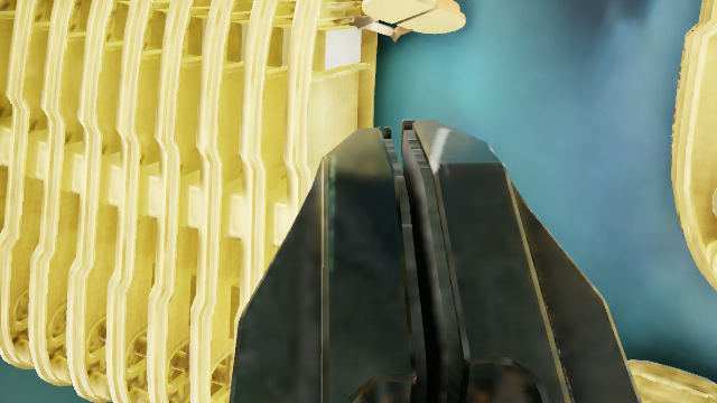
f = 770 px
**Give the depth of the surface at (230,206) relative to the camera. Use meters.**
0.134

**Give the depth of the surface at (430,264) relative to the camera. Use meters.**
0.072

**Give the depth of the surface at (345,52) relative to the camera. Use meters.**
0.131

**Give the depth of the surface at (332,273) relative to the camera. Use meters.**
0.066

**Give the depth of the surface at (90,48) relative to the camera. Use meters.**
0.131

